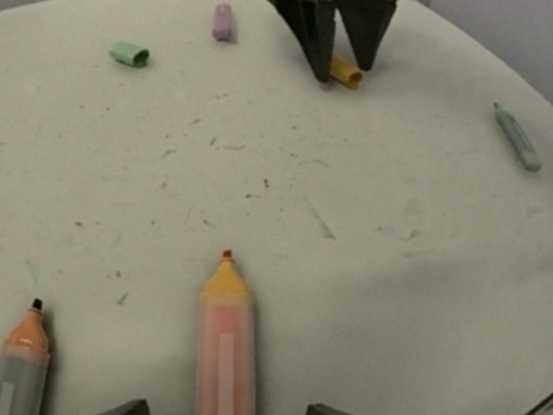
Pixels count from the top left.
Counting only the direction the gripper points, the pinkish pen seen at <230, 333> is ahead of the jaw tips by 32 mm.
The forward offset of the grey green pen seen at <528, 153> from the gripper's fingertips along the gripper's pointing direction is 143 mm.
Projected onto the approach axis, the distance from the fingertips to point <0, 216> comes to 93 mm.
Centering the tool tip on the grey green pen seen at <528, 153> calls for a sideways translation of 271 mm to the right.
